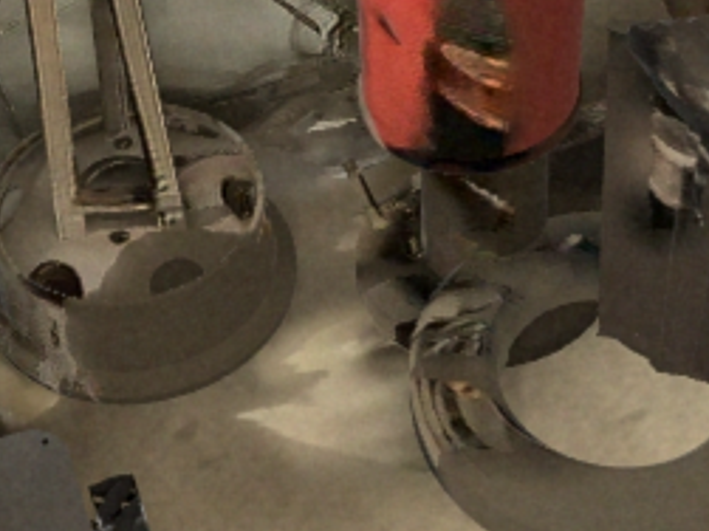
Roughly how far is the point at 216,348 from the metal stand @ 114,49 in the actual scene? In m, please. 0.58 m
Let me know the depth of the tyre @ 532,509. In m, please. 3.14 m
In the actual world, the tyre @ 532,509 is how far from the point at 86,399? In m, please. 0.89 m
distance from camera to the metal stand @ 114,49? In m, please. 3.48 m
Judging by depth only, is the point at 532,97 nearer to the viewer than the point at 86,399? Yes or no? Yes
The point at 216,348 — depth? In m, please. 3.53 m
I'd like the distance from the camera to the point at 523,24. In m, please. 2.92 m
distance from the point at 523,24 to the point at 532,97? In m, please. 0.17 m
